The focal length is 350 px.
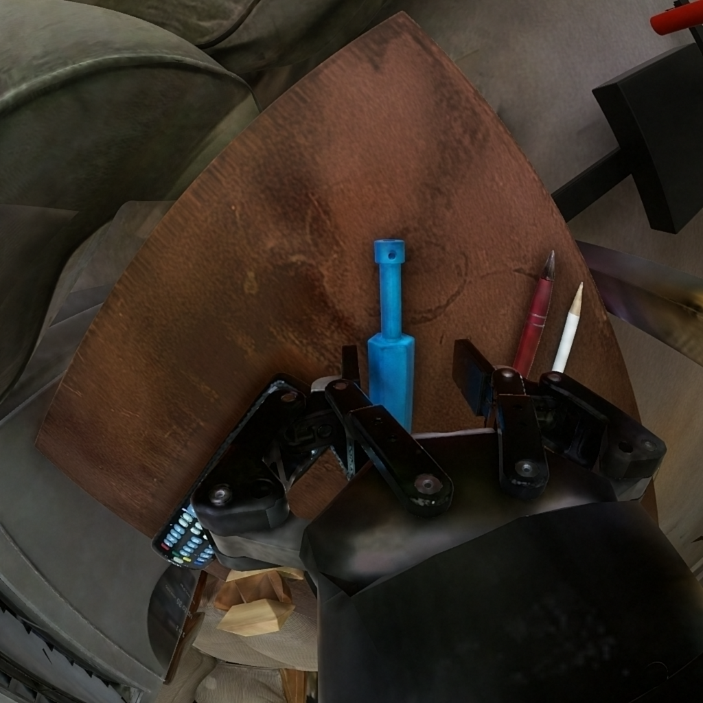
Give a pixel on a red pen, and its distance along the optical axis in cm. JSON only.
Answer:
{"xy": [523, 352], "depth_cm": 18.5}

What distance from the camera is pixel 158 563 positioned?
38.0 centimetres

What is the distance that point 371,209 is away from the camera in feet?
0.519

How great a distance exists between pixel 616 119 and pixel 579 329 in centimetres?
68.3

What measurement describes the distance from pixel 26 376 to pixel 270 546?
0.323m

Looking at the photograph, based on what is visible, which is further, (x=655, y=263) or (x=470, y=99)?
(x=655, y=263)

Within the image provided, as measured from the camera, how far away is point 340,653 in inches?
1.56

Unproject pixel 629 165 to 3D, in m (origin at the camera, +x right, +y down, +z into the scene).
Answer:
(0.620, -0.414, 0.539)

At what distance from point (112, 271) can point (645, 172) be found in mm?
1237

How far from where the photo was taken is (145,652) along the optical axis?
28.8 centimetres

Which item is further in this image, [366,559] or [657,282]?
[657,282]

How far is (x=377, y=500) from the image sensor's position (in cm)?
7.8

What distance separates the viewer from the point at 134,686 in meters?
0.251

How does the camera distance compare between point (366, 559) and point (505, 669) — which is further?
point (366, 559)

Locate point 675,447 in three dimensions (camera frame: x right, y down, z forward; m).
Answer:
(1.495, 0.442, 1.104)

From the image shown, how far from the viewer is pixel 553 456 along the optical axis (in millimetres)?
85

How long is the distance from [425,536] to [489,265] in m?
0.147

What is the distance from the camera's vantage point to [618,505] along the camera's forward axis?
4.0 cm
